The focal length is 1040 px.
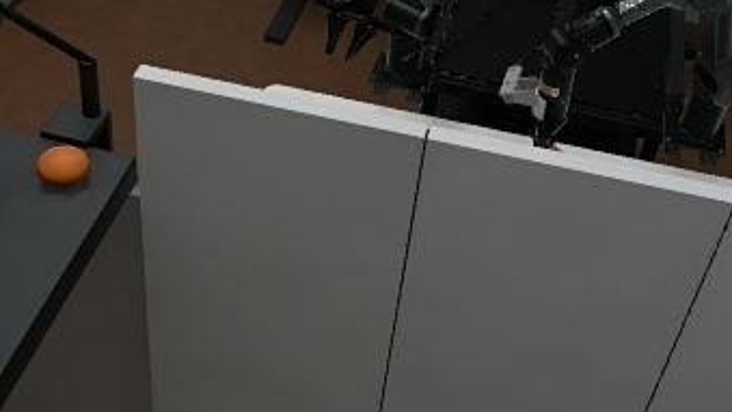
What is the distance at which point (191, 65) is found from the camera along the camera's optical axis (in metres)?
3.429

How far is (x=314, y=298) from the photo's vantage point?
1.598 meters

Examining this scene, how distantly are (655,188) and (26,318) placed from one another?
2.620ft

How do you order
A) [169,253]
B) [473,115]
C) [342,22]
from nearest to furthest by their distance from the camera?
[169,253] → [342,22] → [473,115]

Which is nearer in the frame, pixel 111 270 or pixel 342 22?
pixel 111 270

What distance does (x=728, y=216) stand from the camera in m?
1.325

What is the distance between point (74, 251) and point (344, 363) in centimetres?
49.8

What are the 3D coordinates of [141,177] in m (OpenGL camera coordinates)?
(-0.322, 0.042, -1.506)

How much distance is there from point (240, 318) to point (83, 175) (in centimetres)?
35.6

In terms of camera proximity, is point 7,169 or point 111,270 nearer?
point 7,169

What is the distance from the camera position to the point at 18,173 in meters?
1.482

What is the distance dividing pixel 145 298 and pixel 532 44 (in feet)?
3.560

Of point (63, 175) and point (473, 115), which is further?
point (473, 115)

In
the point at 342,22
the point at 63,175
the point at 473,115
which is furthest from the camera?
the point at 473,115

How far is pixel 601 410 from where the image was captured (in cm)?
162.7

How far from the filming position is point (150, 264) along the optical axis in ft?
5.336

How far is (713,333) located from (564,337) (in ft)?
0.686

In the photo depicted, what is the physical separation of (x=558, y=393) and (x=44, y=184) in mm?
825

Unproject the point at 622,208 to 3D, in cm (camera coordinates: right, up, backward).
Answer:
(33.4, -0.2, -135.3)

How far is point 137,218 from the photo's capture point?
1577 mm

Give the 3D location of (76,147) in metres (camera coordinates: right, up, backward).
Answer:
(-0.422, 0.086, -1.533)

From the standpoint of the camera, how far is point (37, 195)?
1.454 meters

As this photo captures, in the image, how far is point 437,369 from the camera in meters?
1.646
